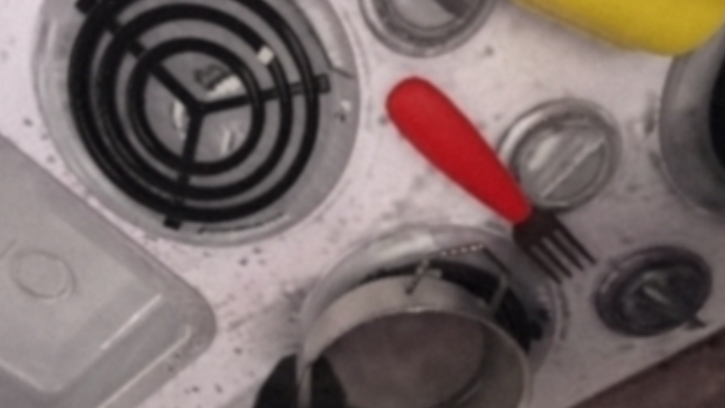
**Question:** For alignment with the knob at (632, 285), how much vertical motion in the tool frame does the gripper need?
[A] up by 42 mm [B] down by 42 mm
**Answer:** A

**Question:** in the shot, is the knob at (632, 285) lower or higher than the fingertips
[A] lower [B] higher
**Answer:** B

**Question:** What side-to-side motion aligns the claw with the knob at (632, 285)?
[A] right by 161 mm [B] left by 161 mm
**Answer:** A

